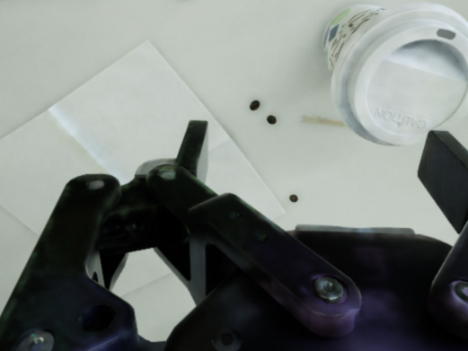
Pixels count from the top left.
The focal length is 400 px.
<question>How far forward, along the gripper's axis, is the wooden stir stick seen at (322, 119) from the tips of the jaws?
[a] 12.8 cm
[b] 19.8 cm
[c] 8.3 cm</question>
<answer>[b] 19.8 cm</answer>
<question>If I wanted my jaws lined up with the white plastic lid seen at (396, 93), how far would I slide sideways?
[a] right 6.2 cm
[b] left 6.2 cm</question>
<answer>[a] right 6.2 cm</answer>
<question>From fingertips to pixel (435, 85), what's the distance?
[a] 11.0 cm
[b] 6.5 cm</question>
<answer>[a] 11.0 cm</answer>
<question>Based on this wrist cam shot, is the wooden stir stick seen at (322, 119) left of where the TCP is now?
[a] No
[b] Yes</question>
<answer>[a] No</answer>
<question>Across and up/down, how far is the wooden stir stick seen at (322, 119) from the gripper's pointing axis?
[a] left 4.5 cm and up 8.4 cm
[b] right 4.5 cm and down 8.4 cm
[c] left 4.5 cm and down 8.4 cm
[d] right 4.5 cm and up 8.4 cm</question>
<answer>[b] right 4.5 cm and down 8.4 cm</answer>
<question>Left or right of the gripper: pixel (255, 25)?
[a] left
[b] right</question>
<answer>[a] left</answer>
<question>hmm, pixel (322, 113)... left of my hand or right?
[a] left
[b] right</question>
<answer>[b] right</answer>
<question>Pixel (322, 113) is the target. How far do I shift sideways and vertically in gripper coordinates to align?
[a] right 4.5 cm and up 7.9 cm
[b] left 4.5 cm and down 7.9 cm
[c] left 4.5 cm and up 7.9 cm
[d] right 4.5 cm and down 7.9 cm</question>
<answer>[d] right 4.5 cm and down 7.9 cm</answer>
